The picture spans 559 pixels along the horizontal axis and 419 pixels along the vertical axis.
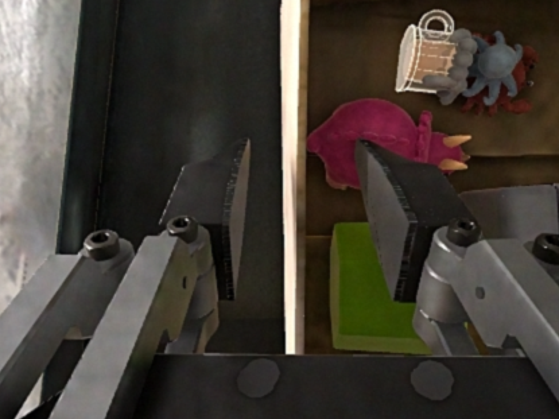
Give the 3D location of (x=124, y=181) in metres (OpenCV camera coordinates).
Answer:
(-0.078, -0.014, 0.205)

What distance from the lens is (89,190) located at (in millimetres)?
195

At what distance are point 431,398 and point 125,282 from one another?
3.9 centimetres

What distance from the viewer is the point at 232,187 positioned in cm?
9.0

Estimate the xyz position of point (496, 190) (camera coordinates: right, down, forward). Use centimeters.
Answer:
(8.3, -0.7, 16.3)

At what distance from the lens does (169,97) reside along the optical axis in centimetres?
20.6

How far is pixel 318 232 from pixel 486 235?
0.072m

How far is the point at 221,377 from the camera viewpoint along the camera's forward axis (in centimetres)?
4.8

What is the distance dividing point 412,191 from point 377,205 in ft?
0.049

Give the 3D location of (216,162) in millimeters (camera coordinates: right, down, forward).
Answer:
(-16, -12, 102)

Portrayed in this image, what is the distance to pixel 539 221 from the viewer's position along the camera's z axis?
15.7 centimetres

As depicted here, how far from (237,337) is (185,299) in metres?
0.151

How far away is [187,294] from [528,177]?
0.193 m

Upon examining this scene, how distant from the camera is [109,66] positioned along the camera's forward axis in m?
0.203

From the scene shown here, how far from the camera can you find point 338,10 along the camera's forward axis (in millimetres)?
197

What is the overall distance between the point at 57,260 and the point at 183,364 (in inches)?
0.91

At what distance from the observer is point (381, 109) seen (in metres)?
0.164

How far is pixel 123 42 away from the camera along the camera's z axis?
206 mm
